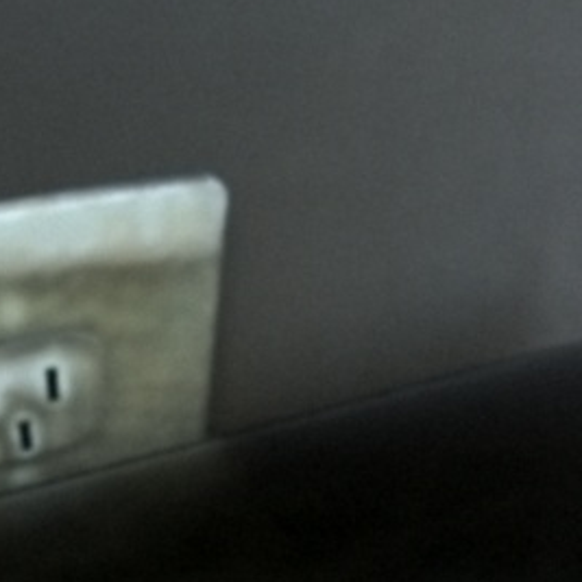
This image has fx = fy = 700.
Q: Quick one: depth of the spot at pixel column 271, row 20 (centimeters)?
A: 11.3 cm.
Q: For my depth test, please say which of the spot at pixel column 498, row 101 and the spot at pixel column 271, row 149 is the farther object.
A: The spot at pixel column 498, row 101.
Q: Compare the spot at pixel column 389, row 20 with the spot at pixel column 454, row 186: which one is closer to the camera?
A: The spot at pixel column 389, row 20.
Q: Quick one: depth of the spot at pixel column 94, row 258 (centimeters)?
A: 11.3 cm.
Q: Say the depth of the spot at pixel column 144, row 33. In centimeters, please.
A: 10.3 cm.
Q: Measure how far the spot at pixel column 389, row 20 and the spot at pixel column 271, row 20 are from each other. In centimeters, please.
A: 2.5 cm.
